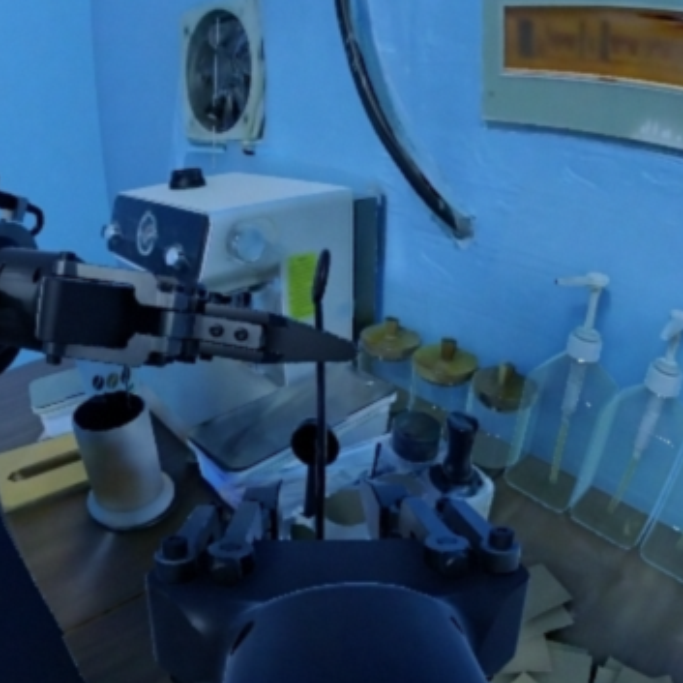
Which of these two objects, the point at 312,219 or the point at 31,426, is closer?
the point at 312,219

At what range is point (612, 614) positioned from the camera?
17.04 inches

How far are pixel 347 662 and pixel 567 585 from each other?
52.0 centimetres

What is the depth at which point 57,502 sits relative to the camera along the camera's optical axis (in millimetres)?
567

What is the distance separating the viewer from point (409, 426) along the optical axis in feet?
1.942

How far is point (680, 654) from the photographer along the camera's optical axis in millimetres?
376

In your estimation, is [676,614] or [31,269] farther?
[676,614]

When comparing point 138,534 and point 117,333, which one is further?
point 138,534

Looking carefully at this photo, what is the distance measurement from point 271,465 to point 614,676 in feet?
1.378

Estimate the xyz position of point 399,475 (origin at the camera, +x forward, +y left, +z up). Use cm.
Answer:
(53.1, -6.2, -13.8)

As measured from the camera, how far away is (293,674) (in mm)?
61

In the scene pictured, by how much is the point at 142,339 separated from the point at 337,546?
10.9 cm

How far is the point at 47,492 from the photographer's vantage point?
0.571 metres

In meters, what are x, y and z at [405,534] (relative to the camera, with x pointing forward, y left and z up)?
(0.148, -0.020, -0.057)

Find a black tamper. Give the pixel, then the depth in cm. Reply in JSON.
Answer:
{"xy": [459, 428], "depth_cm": 50.5}

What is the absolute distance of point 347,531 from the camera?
469mm

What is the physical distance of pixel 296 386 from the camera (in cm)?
70.9

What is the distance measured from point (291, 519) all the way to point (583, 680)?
32.7 cm

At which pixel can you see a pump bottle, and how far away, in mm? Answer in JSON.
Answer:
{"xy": [538, 445], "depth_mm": 569}
